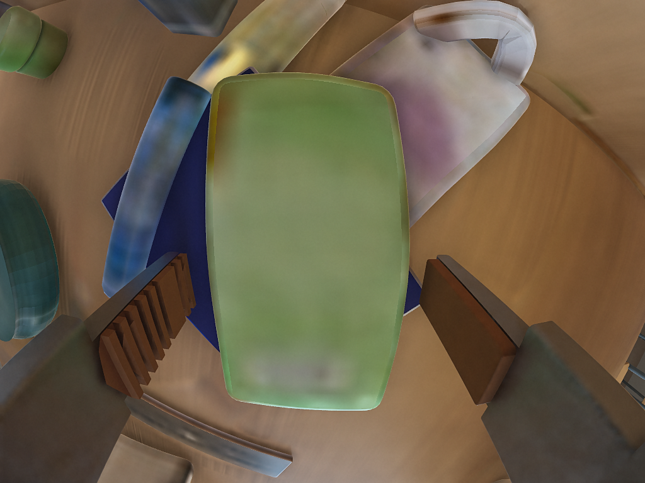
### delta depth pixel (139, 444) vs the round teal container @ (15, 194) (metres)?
0.049 m

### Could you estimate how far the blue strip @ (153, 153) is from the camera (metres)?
0.062 m

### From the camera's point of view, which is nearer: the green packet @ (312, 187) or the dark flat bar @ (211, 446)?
The green packet

